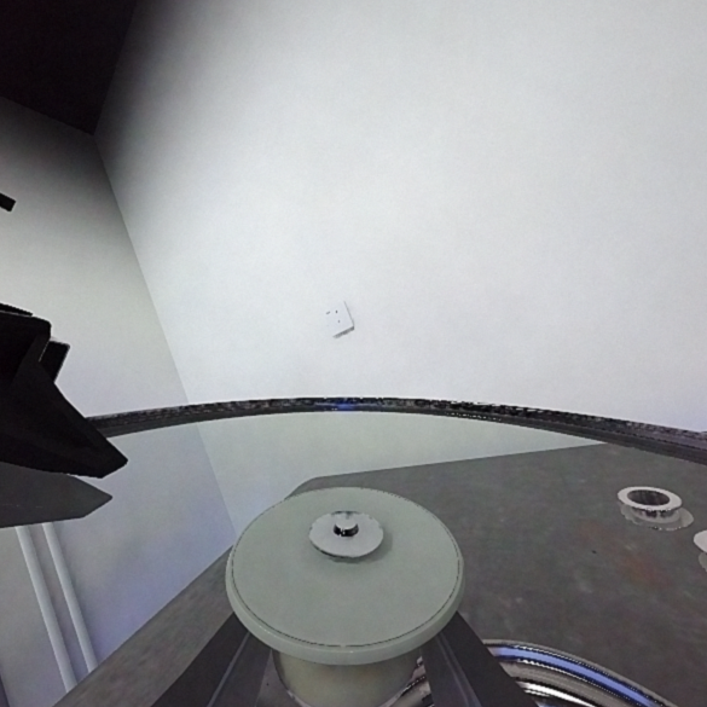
* **the point at x=12, y=289 depth (from camera):** 963 mm.
* **more remote of the point at x=245, y=377 and the point at x=510, y=226:** The point at x=245, y=377.
* **depth offset the point at x=139, y=309 relative to the point at x=672, y=102:** 865 mm.
* **distance camera to the point at x=499, y=154:** 548 mm.
* **Euclidean the point at x=510, y=226–the point at x=245, y=377:** 1026 mm.
* **the point at x=139, y=309 to the point at x=499, y=154 straight line:** 1628 mm.
* **the point at x=672, y=102 → the point at x=412, y=336 length:** 583 mm.
